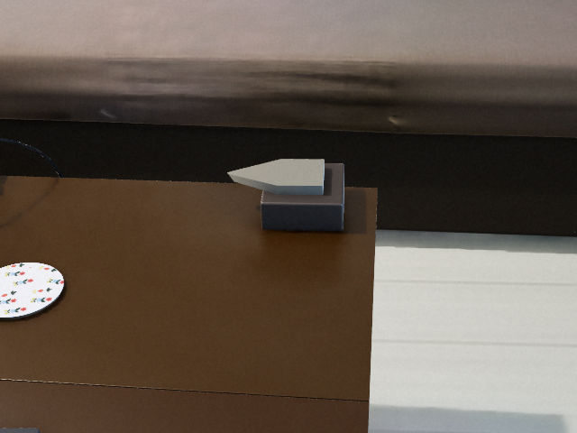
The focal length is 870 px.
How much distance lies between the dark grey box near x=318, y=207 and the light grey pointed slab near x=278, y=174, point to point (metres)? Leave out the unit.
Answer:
0.07
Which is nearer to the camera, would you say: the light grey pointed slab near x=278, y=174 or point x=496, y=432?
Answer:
light grey pointed slab near x=278, y=174
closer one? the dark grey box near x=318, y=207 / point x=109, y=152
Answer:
dark grey box near x=318, y=207
